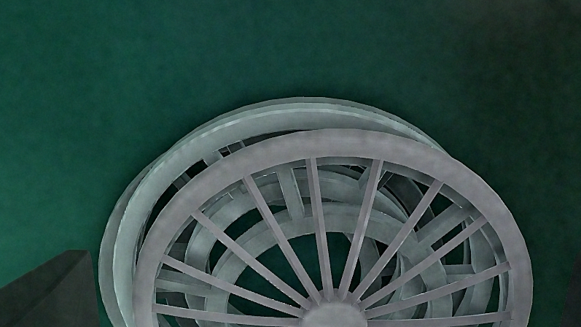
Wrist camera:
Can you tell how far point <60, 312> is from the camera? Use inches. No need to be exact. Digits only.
3
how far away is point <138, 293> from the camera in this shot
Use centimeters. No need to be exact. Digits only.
10
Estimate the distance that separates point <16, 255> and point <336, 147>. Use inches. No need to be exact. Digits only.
2
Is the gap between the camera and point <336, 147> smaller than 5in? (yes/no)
yes
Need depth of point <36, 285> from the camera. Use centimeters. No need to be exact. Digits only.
8
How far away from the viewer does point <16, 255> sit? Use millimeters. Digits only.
124
